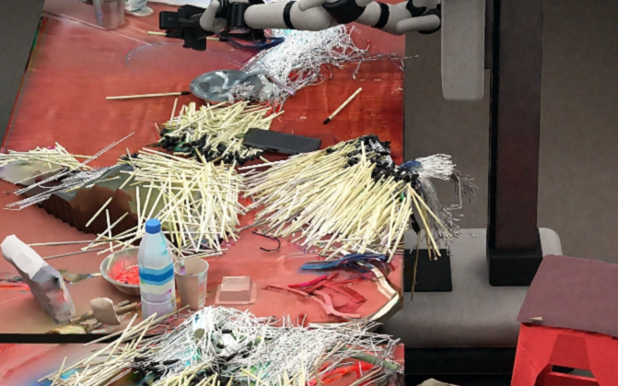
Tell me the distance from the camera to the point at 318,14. 4.45 m
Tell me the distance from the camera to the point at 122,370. 3.74 m
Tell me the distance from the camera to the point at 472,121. 6.16 m
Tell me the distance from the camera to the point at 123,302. 4.02 m
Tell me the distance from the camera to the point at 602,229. 5.55 m
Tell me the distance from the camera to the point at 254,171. 4.52 m
